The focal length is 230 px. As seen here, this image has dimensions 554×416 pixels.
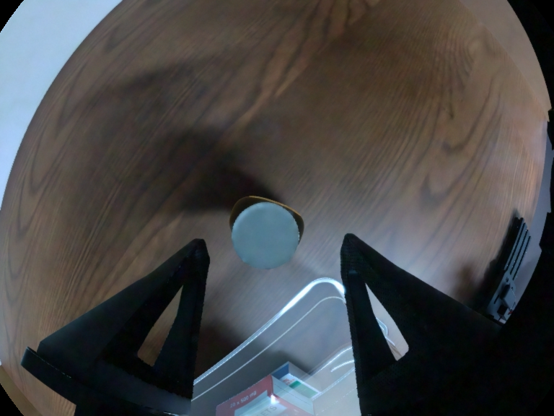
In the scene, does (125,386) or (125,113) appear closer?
(125,386)

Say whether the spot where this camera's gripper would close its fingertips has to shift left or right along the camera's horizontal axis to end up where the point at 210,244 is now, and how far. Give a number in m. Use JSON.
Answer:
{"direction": "left", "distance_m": 0.062}

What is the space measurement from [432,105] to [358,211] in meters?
0.174

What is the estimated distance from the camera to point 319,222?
0.213 meters

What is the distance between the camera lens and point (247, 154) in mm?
210

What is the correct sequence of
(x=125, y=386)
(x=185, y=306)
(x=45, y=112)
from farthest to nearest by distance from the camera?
1. (x=45, y=112)
2. (x=185, y=306)
3. (x=125, y=386)

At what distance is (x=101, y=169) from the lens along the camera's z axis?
0.668 ft

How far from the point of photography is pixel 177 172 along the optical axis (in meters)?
0.208

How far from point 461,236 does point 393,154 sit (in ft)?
0.477

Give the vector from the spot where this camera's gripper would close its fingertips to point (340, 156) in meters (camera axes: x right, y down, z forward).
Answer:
(0.065, -0.069, 0.111)

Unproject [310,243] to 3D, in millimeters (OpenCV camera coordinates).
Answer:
(32, 34, 213)

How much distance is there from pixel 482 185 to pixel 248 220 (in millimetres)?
324

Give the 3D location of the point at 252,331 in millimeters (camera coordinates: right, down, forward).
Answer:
(-25, 130, 213)

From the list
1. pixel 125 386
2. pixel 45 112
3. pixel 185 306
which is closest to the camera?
pixel 125 386

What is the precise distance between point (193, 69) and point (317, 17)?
167 mm

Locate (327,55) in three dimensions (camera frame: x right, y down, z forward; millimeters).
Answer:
(57, -171, 211)

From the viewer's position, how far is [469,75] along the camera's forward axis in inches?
8.63

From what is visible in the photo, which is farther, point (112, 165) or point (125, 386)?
point (112, 165)

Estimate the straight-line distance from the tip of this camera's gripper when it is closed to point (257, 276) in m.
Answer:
0.122

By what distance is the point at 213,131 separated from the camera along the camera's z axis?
0.683 feet

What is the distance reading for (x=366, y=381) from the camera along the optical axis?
63 millimetres

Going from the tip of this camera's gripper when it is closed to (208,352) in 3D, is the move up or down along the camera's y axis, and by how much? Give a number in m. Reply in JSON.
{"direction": "down", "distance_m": 0.145}

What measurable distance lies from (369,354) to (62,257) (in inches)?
13.89

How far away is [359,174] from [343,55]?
141mm

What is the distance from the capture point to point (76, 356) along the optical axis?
2.7cm

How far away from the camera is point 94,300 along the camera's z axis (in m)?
0.205

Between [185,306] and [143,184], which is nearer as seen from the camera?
[185,306]
